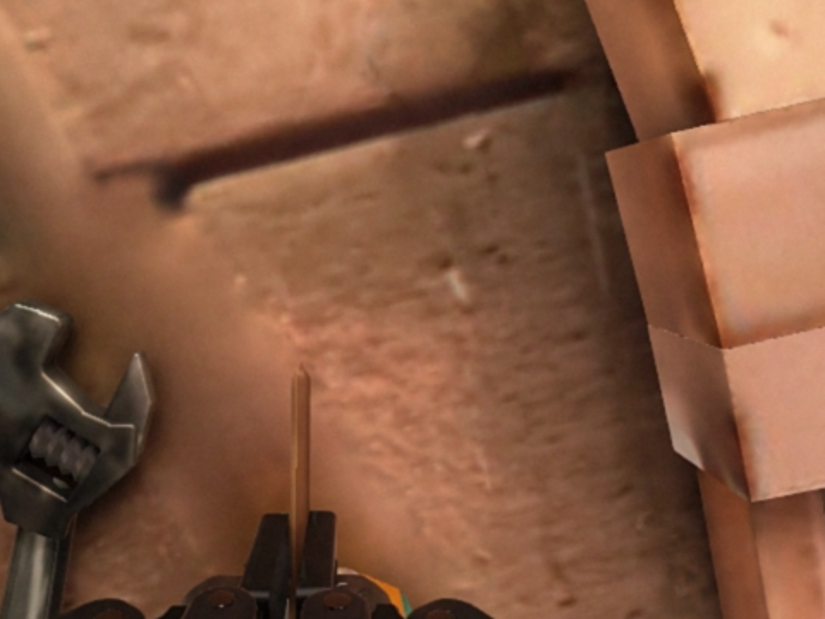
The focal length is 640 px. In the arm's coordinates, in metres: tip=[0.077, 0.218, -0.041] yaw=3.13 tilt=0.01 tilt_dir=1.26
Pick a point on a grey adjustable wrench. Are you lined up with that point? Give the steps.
Grey adjustable wrench: pixel (36, 441)
Spot straight below the gripper: (312, 477)
Gap right in the image: about -0.082 m
Gap up in the image: about 0.016 m
Image right, in the arm's axes = (cos(yaw), sin(yaw)) = (cos(3.13), sin(3.13)) = (-1.000, 0.012)
Image up, in the arm's axes = (-sin(yaw), cos(yaw)) = (-0.012, -1.000)
Move = gap right * image right + gap up * image up = -0.082 * (-1.000, 0.012) + 0.016 * (-0.012, -1.000) = (0.082, -0.017) m
Target = tip + move = (0.077, 0.218) + (0.082, -0.017) = (0.159, 0.201) m
Length of the move = sqrt(0.082^2 + (-0.017)^2) = 0.084 m
Lined up (within 0.02 m)? 0.084 >= 0.02, so no
